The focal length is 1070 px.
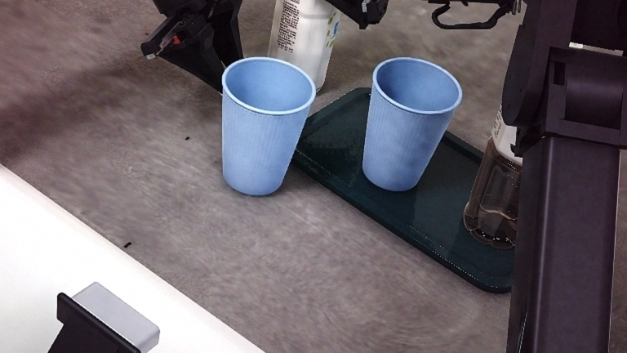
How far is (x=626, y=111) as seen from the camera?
67.5 cm

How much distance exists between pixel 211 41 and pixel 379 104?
0.167 meters

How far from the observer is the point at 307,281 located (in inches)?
35.88

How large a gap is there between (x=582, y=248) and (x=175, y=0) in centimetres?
47.5

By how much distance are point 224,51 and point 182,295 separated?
0.904 ft

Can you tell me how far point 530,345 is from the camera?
63.7 centimetres

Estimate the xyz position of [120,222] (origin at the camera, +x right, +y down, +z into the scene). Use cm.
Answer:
(-16.7, 4.0, 92.5)

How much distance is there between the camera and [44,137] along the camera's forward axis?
992mm

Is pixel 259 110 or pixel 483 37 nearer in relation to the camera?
pixel 259 110

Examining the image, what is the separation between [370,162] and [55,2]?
40.9 cm

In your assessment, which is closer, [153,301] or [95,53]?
[153,301]

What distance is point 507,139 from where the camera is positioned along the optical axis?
91.0cm

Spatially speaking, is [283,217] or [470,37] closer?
[283,217]

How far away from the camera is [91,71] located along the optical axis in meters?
1.082

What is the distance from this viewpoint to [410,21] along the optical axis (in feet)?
4.145

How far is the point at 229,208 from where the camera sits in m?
0.963

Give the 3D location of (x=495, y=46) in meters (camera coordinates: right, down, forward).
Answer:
(0.213, -0.152, 1.255)
